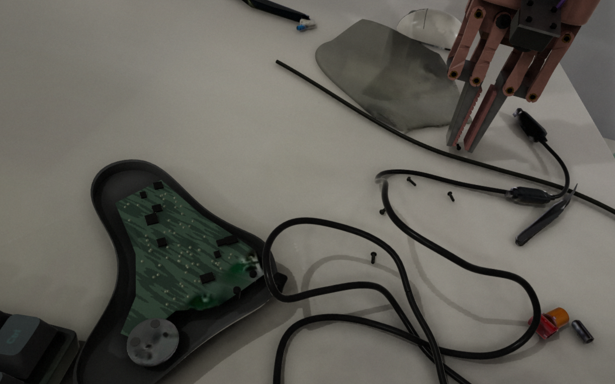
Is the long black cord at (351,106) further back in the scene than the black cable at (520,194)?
yes
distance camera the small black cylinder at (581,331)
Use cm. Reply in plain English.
That's 27.3 cm.
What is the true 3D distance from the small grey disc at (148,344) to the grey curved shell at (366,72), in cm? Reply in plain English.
Roughly 38.3 cm in a straight line.
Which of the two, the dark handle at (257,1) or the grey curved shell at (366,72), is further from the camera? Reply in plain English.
That's the dark handle.
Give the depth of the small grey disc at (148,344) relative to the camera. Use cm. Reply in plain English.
It's roughly 20.1 cm from the lens.
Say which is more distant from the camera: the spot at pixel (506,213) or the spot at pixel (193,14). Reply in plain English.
My answer is the spot at pixel (193,14).
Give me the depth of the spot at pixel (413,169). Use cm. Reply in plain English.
Maybe 38.1 cm.
